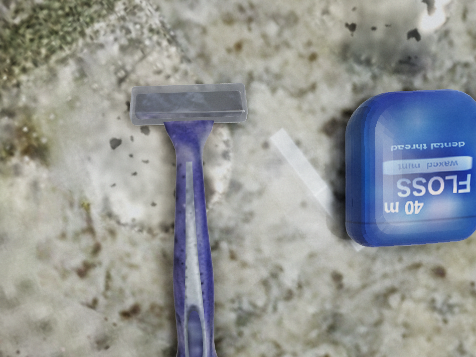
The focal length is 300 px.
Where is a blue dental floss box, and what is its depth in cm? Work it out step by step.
Position in the image: (422, 146)
Opposite edges: (414, 90), (414, 245)
Apparent size = 245 − 90 = 155 px
Actual size ≈ 5.1 cm
Depth = focal length × actual size / apparent size = 300 × 5.1 / 155 = 9.9 cm
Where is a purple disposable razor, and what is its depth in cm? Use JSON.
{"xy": [191, 245], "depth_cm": 9.3}
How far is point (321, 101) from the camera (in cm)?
11.3
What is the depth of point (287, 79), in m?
0.11
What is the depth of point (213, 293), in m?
0.10
